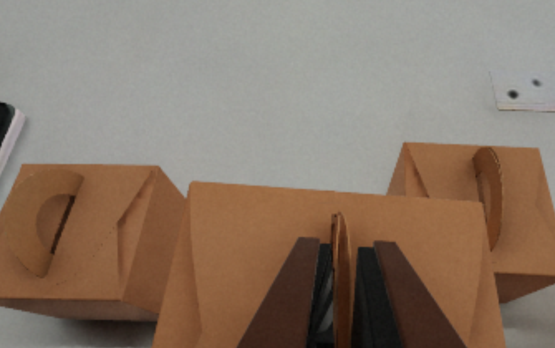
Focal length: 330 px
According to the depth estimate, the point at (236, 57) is 42.6 centimeters from the camera.
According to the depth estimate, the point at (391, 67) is 38.8 centimeters from the camera.
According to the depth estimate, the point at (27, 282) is 21.2 centimeters from the camera.
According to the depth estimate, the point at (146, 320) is 27.0 centimeters from the camera.
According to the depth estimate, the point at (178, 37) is 45.7 centimeters from the camera.
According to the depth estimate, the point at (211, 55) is 43.2 centimeters from the camera.
